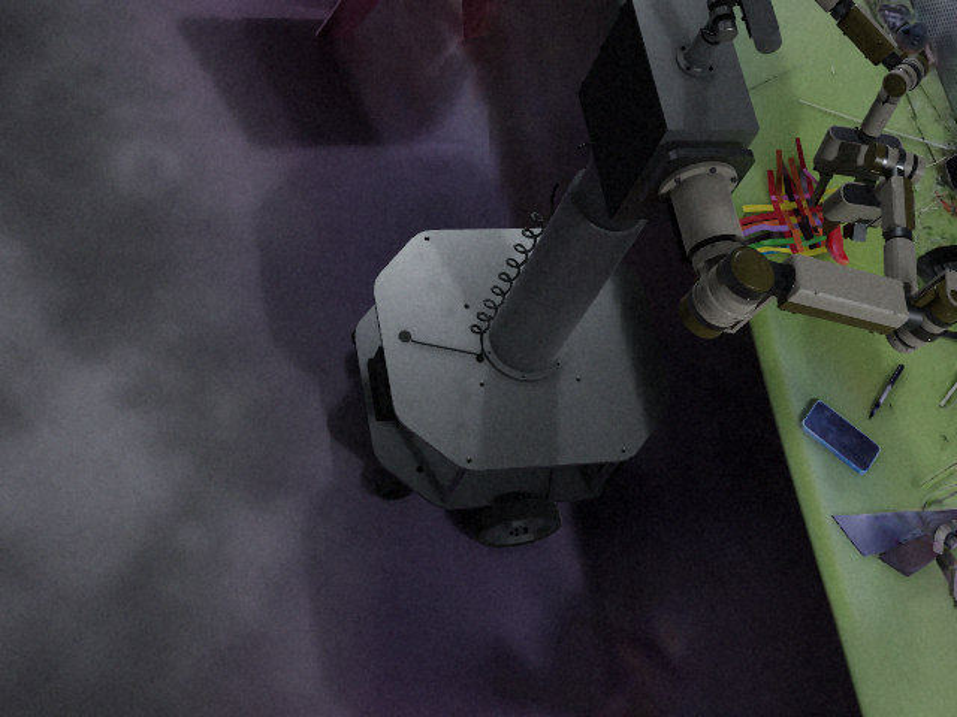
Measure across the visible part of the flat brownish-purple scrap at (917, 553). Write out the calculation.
True span ≈ 9.0 cm
Endpoints: (891, 567), (933, 546)
Apparent span = sqrt((933 - 891)^2 + (567 - 546)^2) = 47 px
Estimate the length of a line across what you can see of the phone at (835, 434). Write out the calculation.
True span ≈ 15.4 cm
Endpoints: (807, 412), (872, 463)
Apparent span = sqrt((872 - 807)^2 + (463 - 412)^2) = 83 px
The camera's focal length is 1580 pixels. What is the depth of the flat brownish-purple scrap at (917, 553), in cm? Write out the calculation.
Depth = focal length * true span / apparent span = 1580 * 9.0 / 47 = 302.6 cm
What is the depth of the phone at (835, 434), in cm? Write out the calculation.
Depth = focal length * true span / apparent span = 1580 * 15.4 / 83 = 293.2 cm
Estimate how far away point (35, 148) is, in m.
3.72
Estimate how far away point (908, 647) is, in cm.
283.5
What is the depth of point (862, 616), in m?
2.84
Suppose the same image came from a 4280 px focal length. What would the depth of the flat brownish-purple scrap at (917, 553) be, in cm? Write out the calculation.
Depth = focal length * true span / apparent span = 4280 * 9.0 / 47 = 819.6 cm
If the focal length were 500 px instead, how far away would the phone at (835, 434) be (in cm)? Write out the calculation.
Depth = focal length * true span / apparent span = 500 * 15.4 / 83 = 92.8 cm
